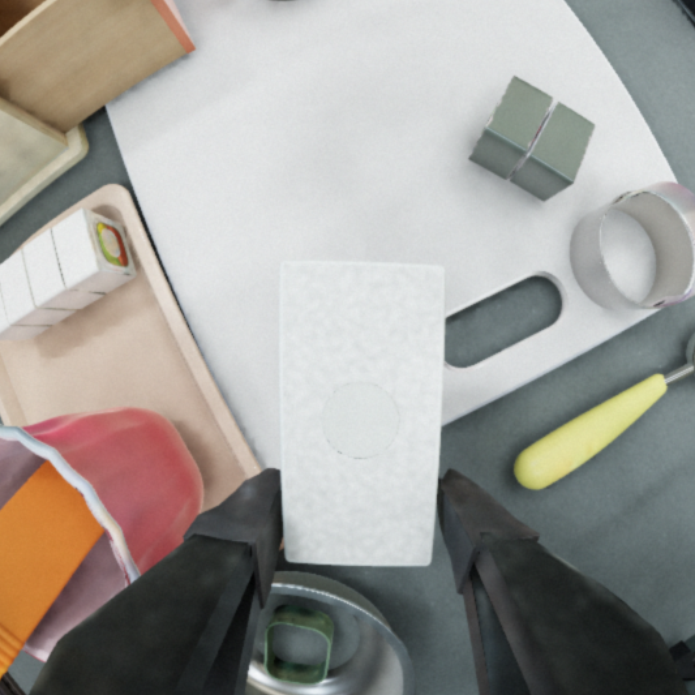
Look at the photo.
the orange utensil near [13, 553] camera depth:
13.3 centimeters.
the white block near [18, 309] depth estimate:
19.1 centimeters.
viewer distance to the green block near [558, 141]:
16.7 centimeters.
